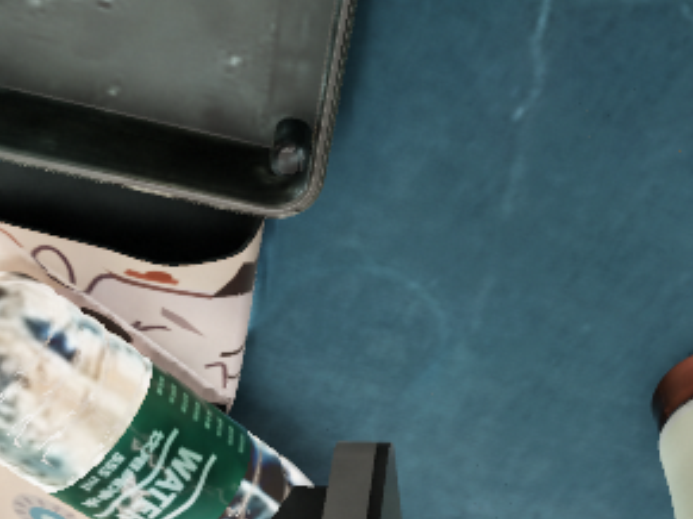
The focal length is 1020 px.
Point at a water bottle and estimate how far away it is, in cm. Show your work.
Position in the image: (17, 396)
Endpoints: (66, 504), (152, 360)
Apparent span = sqrt((152 - 66)^2 + (504 - 360)^2) = 168 px
True span: about 6.4 cm
Distance = focal length * true span / apparent span = 1020 * 6.4 / 168 = 38.9 cm
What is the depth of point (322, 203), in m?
0.379
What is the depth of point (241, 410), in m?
0.456
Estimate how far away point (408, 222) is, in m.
0.386
